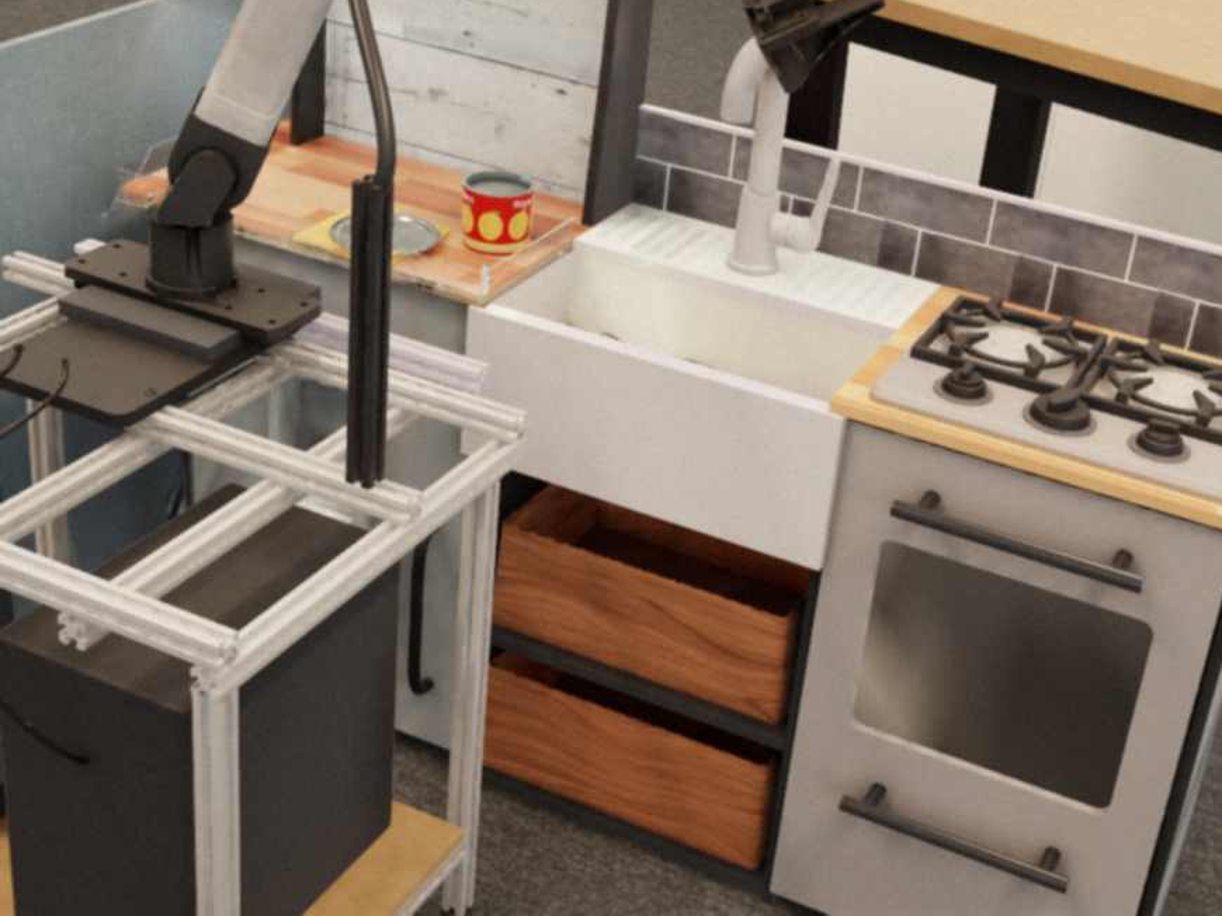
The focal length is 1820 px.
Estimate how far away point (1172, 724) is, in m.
1.420
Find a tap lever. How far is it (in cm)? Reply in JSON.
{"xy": [808, 231], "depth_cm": 161.4}
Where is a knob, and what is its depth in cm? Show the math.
Position in the image: (1065, 413)
Edge pixels: (1029, 409), (1089, 409)
Size in pixels = 1089 - 1029 = 60 px
True size ≈ 4.6 cm
Depth = focal length × true size / size in pixels = 1820 × 4.6 / 60 = 139.5 cm
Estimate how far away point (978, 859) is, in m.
1.495
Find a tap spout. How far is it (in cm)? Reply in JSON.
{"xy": [746, 72], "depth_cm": 150.6}
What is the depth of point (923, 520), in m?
1.399
